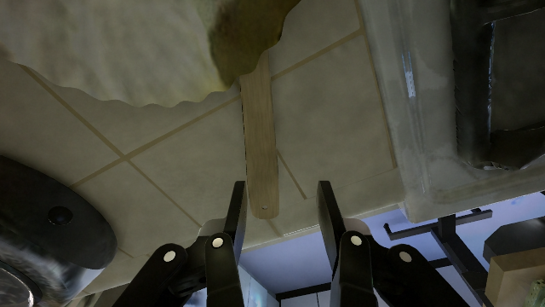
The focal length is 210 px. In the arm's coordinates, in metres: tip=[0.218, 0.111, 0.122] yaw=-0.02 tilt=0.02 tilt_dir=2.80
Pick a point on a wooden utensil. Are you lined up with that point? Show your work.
Wooden utensil: at (258, 88)
Where the gripper would land: (281, 158)
Offset right in the picture: about -0.015 m
Offset up in the picture: about 0.056 m
Picture right, in the arm's axes = (cos(yaw), sin(yaw)) = (cos(-0.02), sin(-0.02)) = (1.000, -0.020)
Picture up, in the arm's axes = (-sin(yaw), cos(yaw)) = (0.020, 1.000)
Move = offset right * picture right + offset up * picture up = -0.015 * (1.000, -0.020) + 0.056 * (0.020, 1.000) = (-0.014, 0.056) m
Goal = tip + move = (0.218, 0.111) + (-0.014, 0.056) = (0.204, 0.167) m
Length of the move = sqrt((-0.014)^2 + 0.056^2) = 0.058 m
Lined up (within 0.02 m)? 0.058 >= 0.02, so no
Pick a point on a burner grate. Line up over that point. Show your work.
Burner grate: at (477, 59)
Where the gripper would land: (281, 158)
Offset right in the picture: about 0.111 m
Offset up in the picture: about 0.073 m
Picture right, in the arm's axes = (cos(yaw), sin(yaw)) = (cos(-0.02), sin(-0.02)) = (1.000, -0.020)
Picture up, in the arm's axes = (-sin(yaw), cos(yaw)) = (0.020, 1.000)
Move = offset right * picture right + offset up * picture up = 0.111 * (1.000, -0.020) + 0.073 * (0.020, 1.000) = (0.112, 0.071) m
Goal = tip + move = (0.218, 0.111) + (0.112, 0.071) = (0.330, 0.182) m
Length of the move = sqrt(0.112^2 + 0.071^2) = 0.133 m
Lined up before moving (within 0.02 m)? 0.133 >= 0.02, so no
